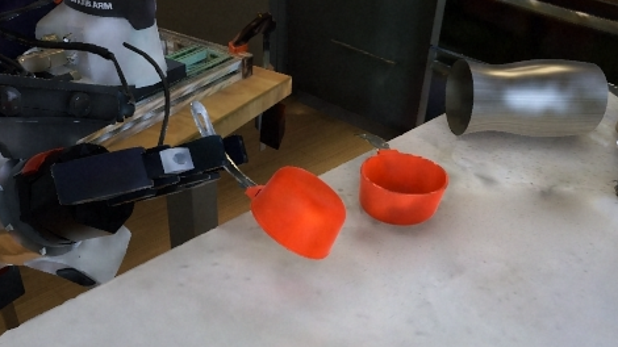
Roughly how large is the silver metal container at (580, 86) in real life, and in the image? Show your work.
Actual span ~ 17.5 cm
Opposite edges: (444, 96), (607, 98)
Apparent span = sqrt((607 - 444)**2 + (98 - 96)**2) = 163 px
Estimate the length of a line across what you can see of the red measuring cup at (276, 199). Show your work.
Actual span ~ 7.9 cm
Opposite edges: (238, 180), (339, 231)
Apparent span = sqrt((339 - 238)**2 + (231 - 180)**2) = 113 px
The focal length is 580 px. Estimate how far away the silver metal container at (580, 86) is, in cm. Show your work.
Depth = focal length * actual span / apparent span = 580 * 17.5 / 163 = 62.3 cm
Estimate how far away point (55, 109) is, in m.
0.464
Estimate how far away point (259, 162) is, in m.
2.341
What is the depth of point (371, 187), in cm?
45.9
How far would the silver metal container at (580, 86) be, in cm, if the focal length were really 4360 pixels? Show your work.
Depth = focal length * actual span / apparent span = 4360 * 17.5 / 163 = 468.1 cm
